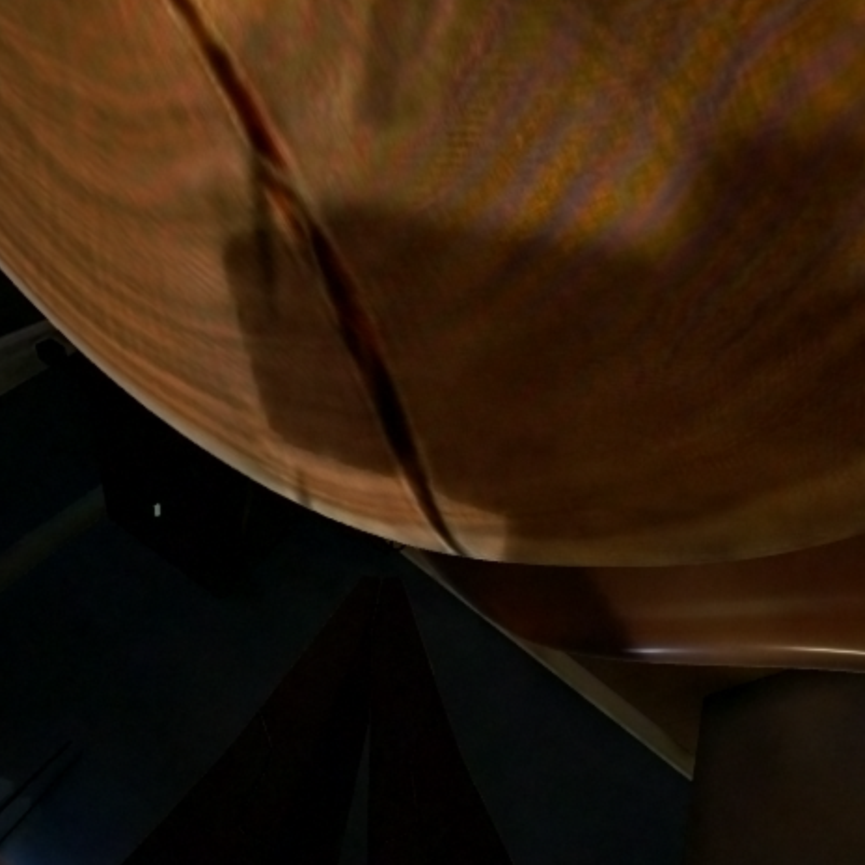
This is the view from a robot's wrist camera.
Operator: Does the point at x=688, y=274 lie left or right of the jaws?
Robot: Right.
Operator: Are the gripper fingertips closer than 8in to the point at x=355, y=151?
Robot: Yes.
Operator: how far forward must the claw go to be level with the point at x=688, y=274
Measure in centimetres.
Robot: Roughly 2.2cm.
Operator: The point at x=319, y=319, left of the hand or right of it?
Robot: Left.
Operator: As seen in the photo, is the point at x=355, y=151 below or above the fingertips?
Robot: Above.
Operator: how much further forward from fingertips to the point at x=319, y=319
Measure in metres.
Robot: Roughly 0.053m.
